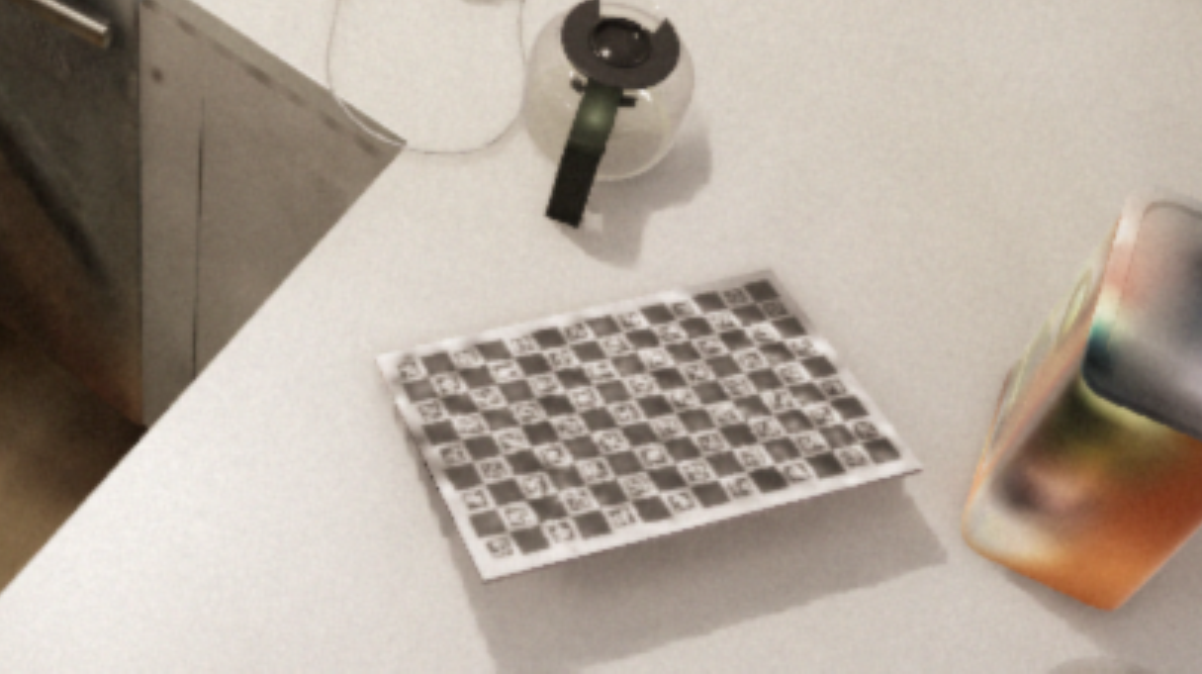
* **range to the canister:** 1.09 m.
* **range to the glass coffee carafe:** 1.35 m.
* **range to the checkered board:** 1.24 m.
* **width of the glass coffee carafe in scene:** 0.13 m.
